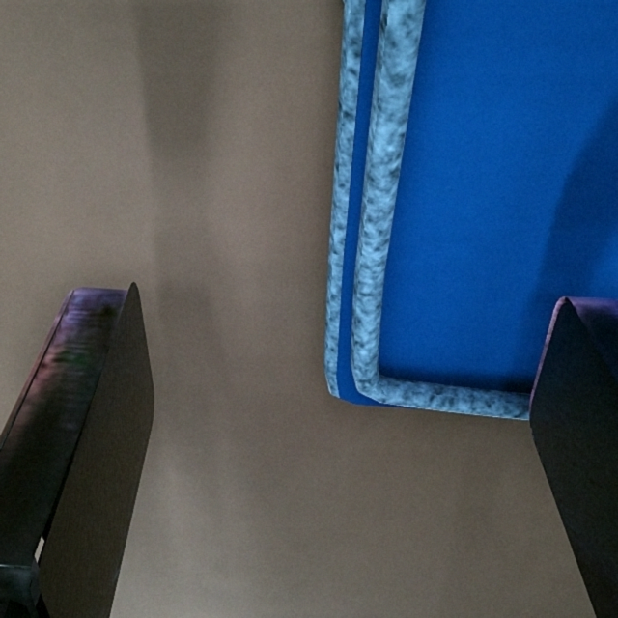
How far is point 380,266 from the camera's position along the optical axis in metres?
0.087

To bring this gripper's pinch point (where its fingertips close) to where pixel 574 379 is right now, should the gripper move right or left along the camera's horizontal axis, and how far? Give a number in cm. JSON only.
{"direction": "right", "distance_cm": 2.4}

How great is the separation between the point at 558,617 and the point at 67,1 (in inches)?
6.79

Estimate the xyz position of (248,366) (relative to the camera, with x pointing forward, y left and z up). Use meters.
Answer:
(0.118, 0.011, -0.010)

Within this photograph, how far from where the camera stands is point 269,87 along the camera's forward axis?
90 millimetres

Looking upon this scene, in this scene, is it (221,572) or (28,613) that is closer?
(28,613)

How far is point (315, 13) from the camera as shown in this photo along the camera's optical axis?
8.5 cm

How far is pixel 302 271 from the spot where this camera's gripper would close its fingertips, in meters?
0.025

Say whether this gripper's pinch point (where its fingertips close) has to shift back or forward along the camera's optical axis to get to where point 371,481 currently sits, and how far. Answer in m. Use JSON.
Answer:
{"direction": "forward", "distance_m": 0.050}

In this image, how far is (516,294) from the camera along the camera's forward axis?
96 mm

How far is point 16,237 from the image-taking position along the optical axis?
0.337ft

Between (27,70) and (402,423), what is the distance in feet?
0.285

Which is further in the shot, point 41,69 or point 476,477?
point 476,477

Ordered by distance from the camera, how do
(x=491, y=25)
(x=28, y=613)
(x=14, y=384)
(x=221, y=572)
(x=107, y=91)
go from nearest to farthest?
(x=28, y=613) → (x=491, y=25) → (x=107, y=91) → (x=14, y=384) → (x=221, y=572)

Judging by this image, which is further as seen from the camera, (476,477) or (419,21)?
(476,477)

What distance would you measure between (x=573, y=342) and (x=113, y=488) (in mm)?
53

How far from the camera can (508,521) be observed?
145 mm

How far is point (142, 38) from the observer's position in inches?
3.39

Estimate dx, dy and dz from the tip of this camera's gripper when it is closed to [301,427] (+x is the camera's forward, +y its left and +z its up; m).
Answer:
(0.041, 0.008, -0.017)

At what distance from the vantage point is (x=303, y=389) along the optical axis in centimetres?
12.2

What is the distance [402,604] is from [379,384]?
88 millimetres

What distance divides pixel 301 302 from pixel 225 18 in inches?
1.79

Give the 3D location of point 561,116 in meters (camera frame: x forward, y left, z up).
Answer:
(0.077, -0.030, 0.023)

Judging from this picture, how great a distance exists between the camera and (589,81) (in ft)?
0.243

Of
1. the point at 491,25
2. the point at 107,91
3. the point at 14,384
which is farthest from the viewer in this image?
the point at 14,384

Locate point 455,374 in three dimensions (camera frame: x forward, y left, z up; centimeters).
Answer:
(10.4, -2.3, -1.0)
